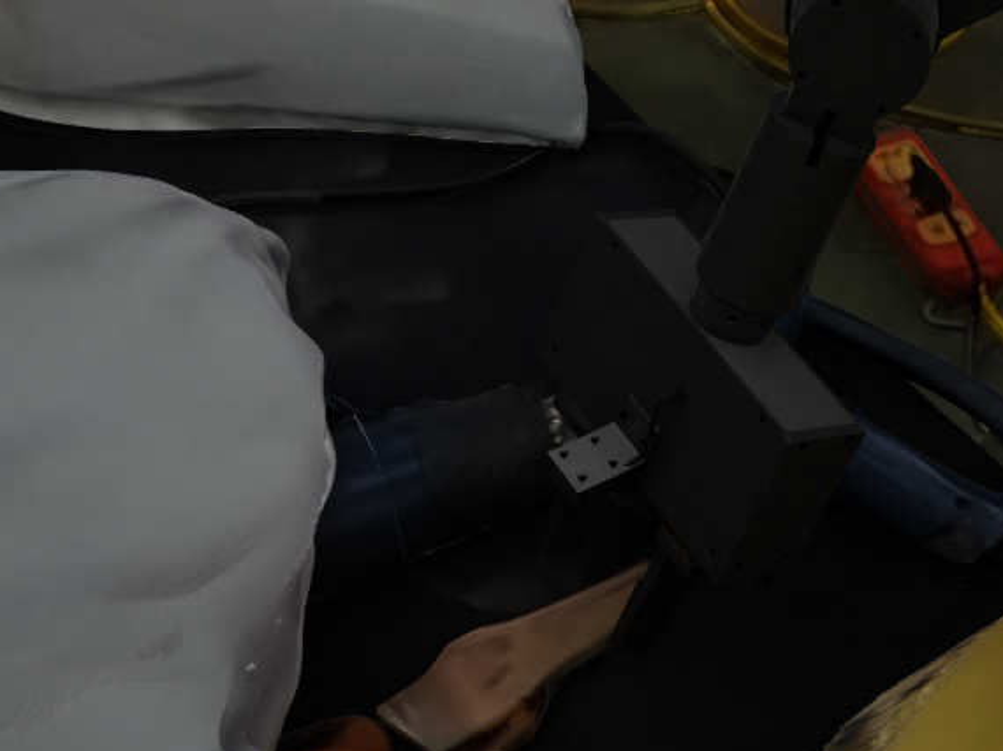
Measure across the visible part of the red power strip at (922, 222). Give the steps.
True size ≈ 5.5 cm
Edges: (901, 237), (962, 196)
Size in the image = √((962 − 901)² + (237 − 196)²) = 73 px
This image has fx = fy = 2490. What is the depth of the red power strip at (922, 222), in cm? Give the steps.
Distance = focal length × true size / size in the image = 2490 × 5.5 / 73 = 187.6 cm
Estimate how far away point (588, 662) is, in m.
1.185
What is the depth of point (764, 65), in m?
1.992
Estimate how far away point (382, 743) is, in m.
1.120
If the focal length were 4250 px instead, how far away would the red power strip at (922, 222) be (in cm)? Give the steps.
Distance = focal length × true size / size in the image = 4250 × 5.5 / 73 = 320.2 cm
